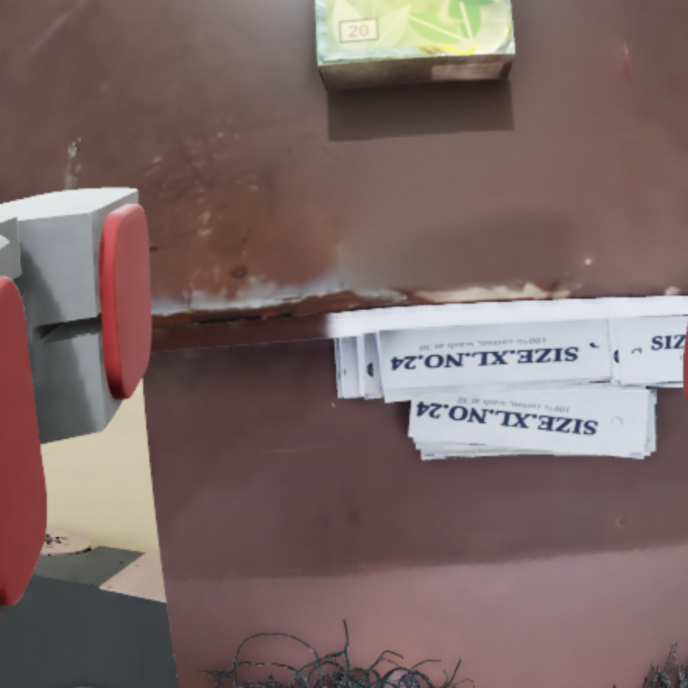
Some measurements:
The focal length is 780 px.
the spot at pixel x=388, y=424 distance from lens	41.4 cm
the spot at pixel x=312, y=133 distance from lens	25.2 cm
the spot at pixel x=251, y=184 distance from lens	25.3 cm
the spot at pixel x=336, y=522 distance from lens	41.6 cm
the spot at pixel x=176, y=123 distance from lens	25.6 cm
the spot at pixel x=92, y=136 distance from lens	25.8 cm
